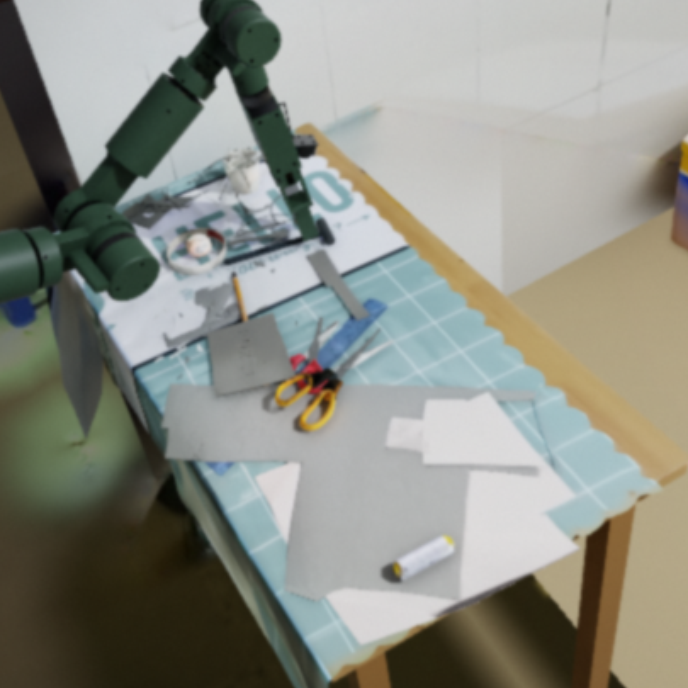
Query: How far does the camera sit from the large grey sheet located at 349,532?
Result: Around 42.1 in.
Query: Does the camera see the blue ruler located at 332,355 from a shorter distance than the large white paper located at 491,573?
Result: No.
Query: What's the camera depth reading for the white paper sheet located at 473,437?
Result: Around 44.8 in.
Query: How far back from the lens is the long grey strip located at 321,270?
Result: Around 54.0 in.
